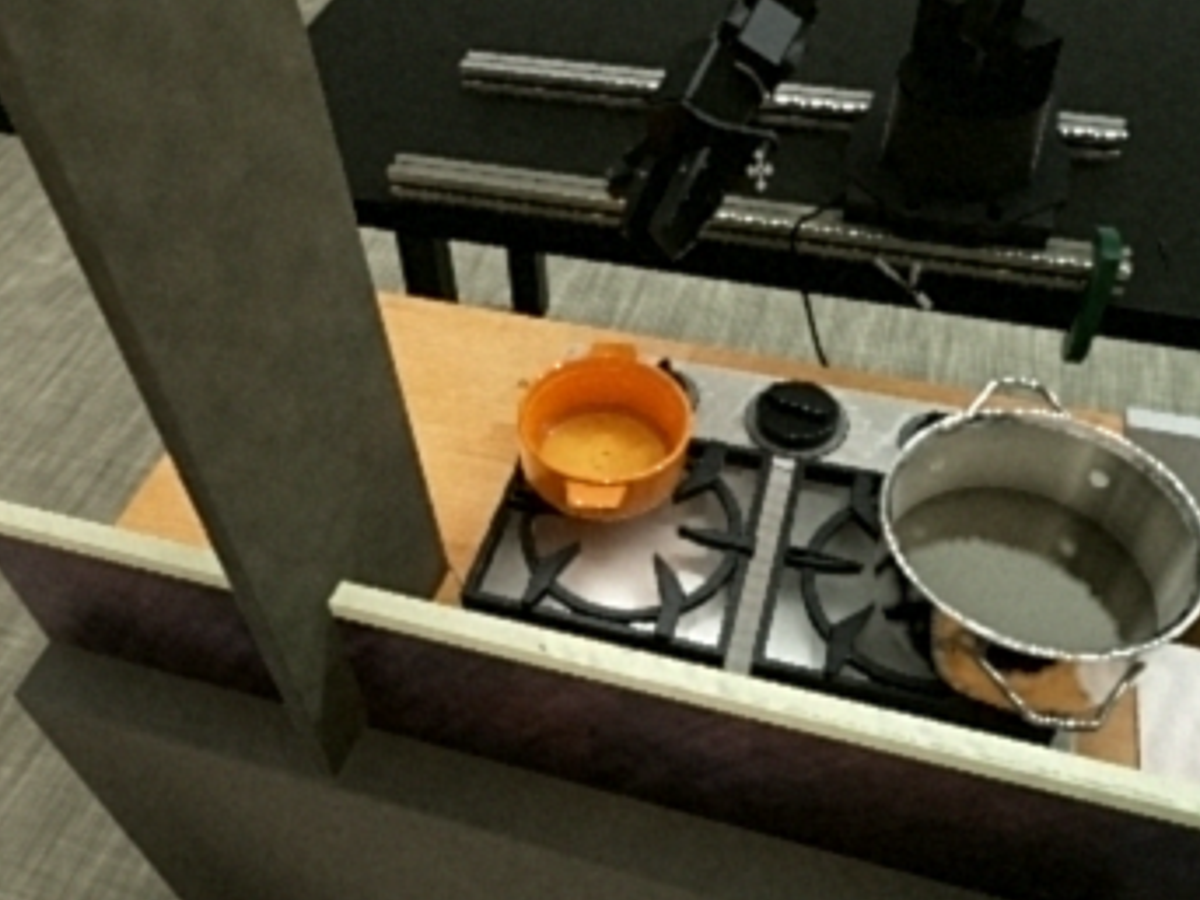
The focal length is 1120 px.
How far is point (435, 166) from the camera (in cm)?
88.3
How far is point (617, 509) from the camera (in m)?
0.577
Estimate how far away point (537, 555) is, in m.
0.586
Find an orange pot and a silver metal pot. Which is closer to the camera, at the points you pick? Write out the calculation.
Orange pot: pixel (638, 418), depth ≈ 63.5 cm
Silver metal pot: pixel (1082, 593), depth ≈ 53.7 cm
Comparison: 53.7 < 63.5
Answer: silver metal pot
